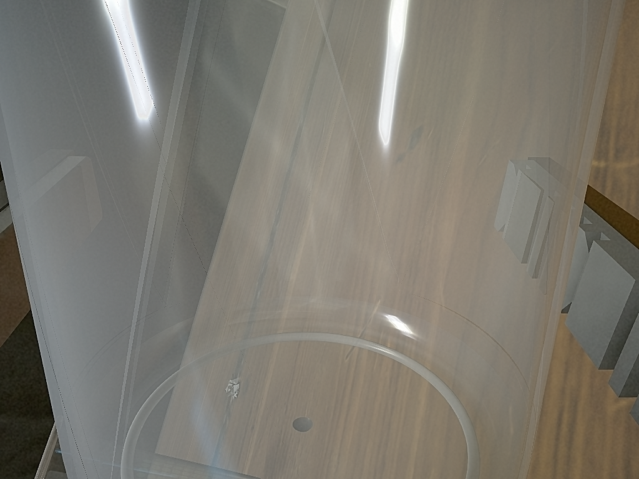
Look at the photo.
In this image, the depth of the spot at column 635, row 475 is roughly 4.5 in.
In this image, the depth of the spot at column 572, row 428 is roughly 5.2 in.
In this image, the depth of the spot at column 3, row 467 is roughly 21.9 in.
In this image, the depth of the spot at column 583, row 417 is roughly 5.1 in.
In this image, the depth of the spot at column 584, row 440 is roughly 5.0 in.
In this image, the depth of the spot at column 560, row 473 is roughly 5.1 in.
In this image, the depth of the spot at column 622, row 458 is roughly 4.6 in.
